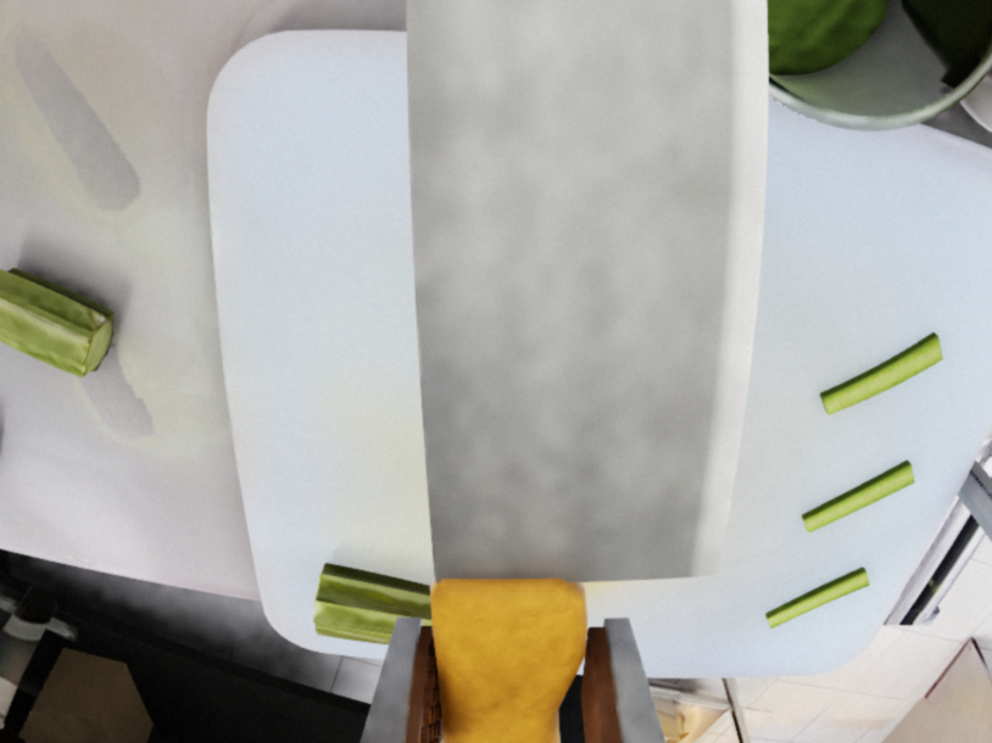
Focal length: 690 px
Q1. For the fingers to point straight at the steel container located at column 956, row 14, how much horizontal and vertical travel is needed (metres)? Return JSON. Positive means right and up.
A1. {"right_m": 0.159, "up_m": 0.142}

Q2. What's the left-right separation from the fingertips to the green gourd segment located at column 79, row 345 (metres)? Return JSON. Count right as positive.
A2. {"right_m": -0.206}

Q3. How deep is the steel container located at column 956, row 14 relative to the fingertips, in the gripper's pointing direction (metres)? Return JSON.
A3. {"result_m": 0.144}

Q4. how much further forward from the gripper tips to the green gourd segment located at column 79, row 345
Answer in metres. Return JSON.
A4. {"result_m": 0.181}

